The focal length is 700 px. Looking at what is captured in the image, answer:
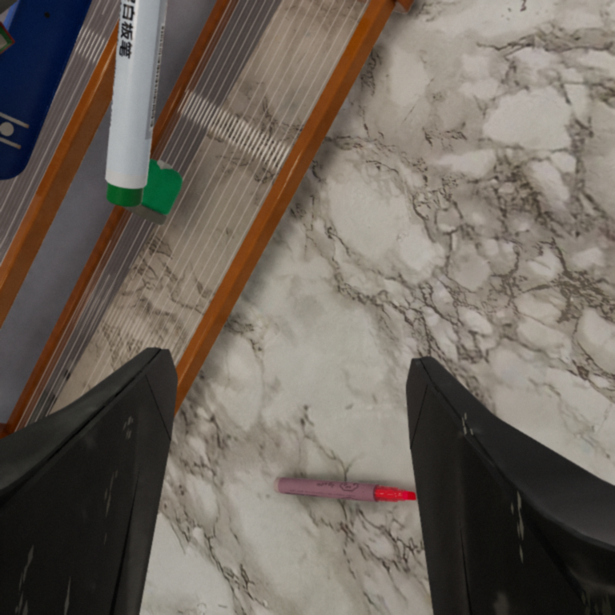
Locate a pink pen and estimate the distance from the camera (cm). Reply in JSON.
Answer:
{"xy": [390, 492], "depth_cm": 41.1}

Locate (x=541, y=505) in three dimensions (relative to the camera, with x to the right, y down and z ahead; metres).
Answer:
(0.024, 0.020, 0.072)

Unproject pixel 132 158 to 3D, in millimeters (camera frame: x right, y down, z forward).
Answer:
(-43, -37, 171)

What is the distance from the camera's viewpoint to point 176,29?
0.606 metres

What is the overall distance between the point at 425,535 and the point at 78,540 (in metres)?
0.064

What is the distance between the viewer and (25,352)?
0.691 meters

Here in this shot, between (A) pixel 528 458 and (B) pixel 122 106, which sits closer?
(A) pixel 528 458

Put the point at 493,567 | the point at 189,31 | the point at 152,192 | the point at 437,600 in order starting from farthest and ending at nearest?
the point at 189,31 → the point at 152,192 → the point at 437,600 → the point at 493,567

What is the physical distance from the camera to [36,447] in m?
0.086

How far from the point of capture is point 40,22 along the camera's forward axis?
42.8 cm

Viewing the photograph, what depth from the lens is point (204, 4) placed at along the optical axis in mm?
609

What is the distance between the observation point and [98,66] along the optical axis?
1.370 ft

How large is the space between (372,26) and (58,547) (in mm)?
456

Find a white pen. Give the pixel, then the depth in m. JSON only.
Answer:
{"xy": [126, 173], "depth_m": 0.172}

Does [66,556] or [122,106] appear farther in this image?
[122,106]

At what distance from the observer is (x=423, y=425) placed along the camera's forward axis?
12.6 centimetres

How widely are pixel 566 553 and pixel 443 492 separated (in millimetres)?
48

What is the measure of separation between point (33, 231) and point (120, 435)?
0.359 metres

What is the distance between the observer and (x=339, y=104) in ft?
1.604
